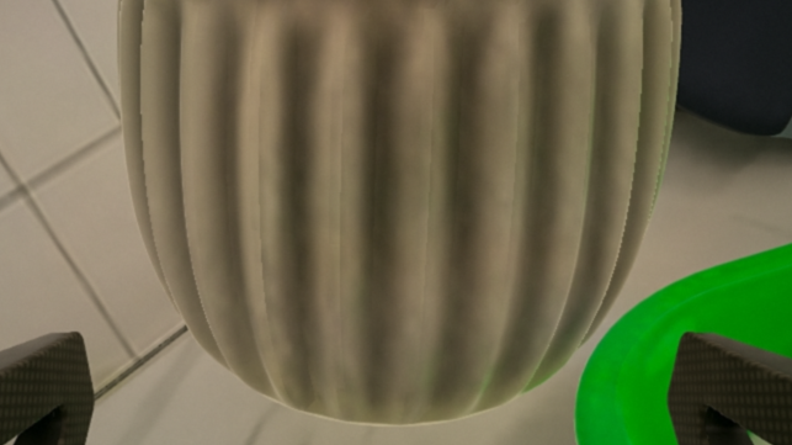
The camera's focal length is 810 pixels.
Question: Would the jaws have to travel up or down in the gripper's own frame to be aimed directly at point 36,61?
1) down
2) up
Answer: 1

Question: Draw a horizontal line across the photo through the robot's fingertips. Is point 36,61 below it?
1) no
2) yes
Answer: 1

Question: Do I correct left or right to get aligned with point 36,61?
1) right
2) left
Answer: 2

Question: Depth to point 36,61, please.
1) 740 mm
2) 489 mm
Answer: 2

